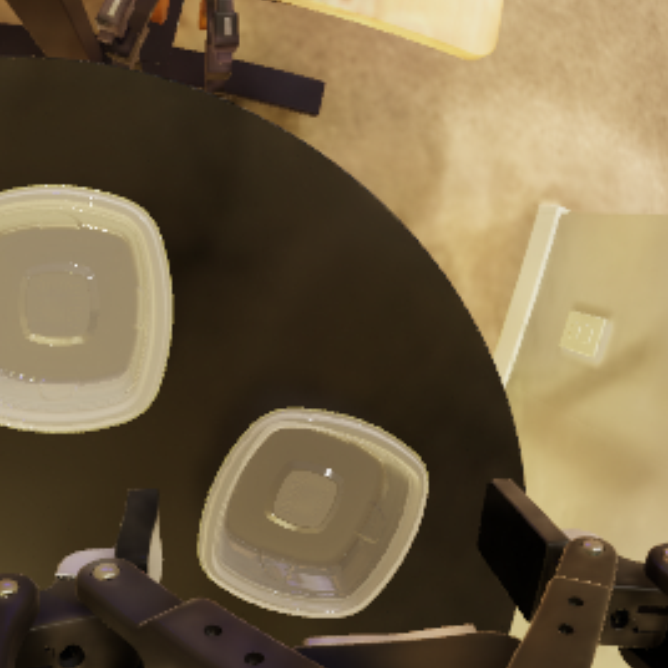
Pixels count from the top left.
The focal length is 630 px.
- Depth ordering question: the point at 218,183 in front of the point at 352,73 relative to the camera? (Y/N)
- Y.
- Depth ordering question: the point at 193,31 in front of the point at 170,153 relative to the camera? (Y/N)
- N.
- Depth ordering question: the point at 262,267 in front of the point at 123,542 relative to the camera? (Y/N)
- N.
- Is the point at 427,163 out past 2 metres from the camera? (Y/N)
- N.
